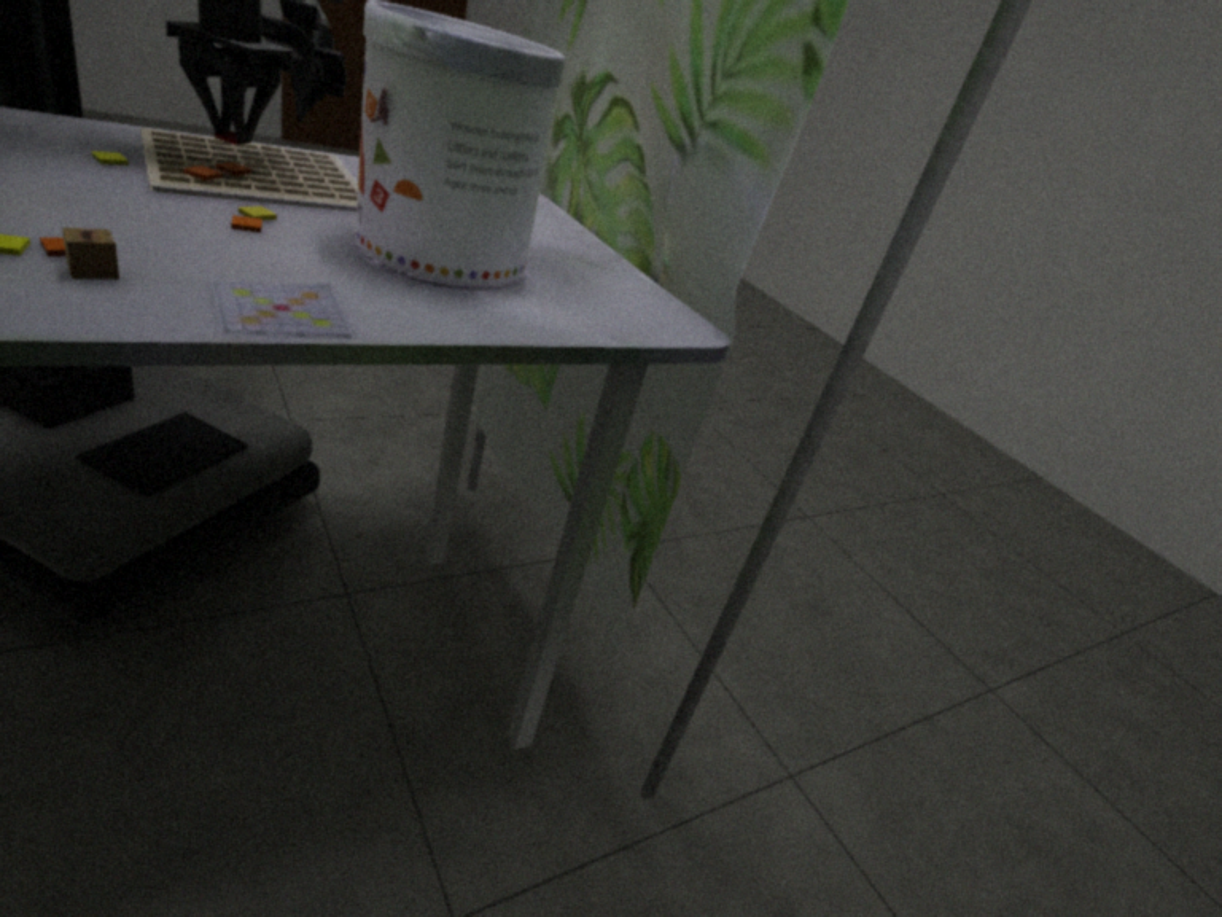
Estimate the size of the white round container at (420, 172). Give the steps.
Real span ≈ 18.8 cm
Opposite edges: (426, 283), (461, 70)
Span in pixels = √((461 - 426)² + (283 - 70)²) = 216 px
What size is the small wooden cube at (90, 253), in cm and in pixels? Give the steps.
Real span ≈ 3.8 cm
Opposite edges: (90, 229), (90, 279)
Span in pixels = 279 - 229 = 50 px
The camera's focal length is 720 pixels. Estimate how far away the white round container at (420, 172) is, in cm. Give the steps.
Depth = focal length · real span / span in pixels = 720 · 18.8 / 216 = 62.7 cm
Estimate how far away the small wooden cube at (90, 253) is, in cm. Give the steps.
Depth = focal length · real span / span in pixels = 720 · 3.8 / 50 = 54.7 cm
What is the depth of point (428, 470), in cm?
170.4
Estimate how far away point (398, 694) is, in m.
1.175
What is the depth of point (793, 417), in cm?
247.8
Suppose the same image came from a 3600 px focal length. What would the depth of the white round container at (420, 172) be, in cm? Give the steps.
Depth = focal length · real span / span in pixels = 3600 · 18.8 / 216 = 313.3 cm
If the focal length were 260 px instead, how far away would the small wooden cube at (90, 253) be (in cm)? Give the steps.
Depth = focal length · real span / span in pixels = 260 · 3.8 / 50 = 19.8 cm
